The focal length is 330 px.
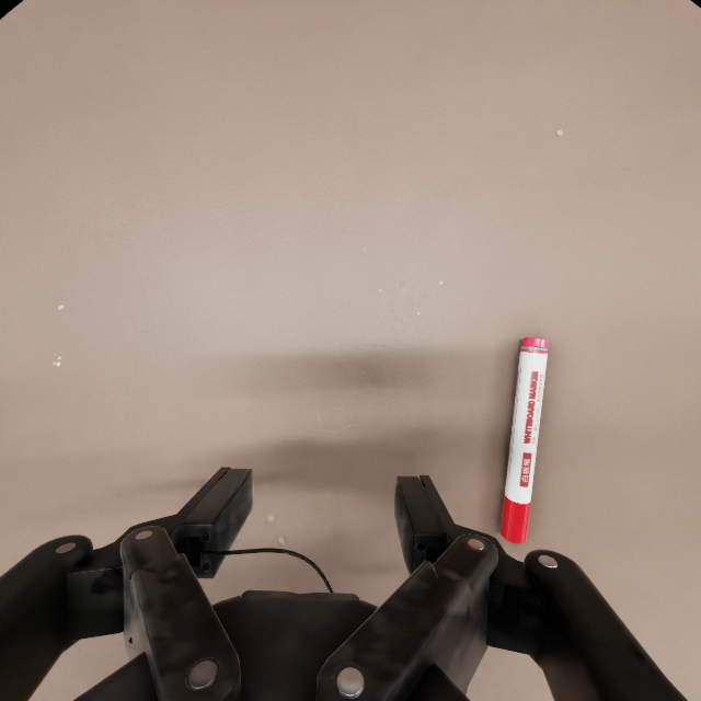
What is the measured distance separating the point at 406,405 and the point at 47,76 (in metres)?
0.34

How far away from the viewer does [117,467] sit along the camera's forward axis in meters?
0.24

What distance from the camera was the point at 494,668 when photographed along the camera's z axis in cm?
25.4

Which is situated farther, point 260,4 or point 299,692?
point 260,4

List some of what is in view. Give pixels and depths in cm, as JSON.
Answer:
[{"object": "whiteboard marker", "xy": [523, 483], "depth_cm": 22.7}]

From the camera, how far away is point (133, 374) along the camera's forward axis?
0.24 metres

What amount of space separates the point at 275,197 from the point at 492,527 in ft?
0.94

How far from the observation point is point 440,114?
227 millimetres

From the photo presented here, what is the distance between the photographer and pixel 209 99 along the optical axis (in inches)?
8.92

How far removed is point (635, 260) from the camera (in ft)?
0.77

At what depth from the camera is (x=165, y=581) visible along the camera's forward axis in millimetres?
81

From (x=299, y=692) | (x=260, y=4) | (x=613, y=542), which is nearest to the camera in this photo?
(x=299, y=692)

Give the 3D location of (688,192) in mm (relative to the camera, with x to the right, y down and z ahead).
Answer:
(235, -110, 231)

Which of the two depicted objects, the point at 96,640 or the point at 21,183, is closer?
the point at 21,183

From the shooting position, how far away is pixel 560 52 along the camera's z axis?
8.84 inches

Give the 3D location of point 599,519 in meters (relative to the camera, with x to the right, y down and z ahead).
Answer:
(0.185, 0.125, 0.246)

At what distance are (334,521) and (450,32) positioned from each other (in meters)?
0.35

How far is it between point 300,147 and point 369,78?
0.215 ft
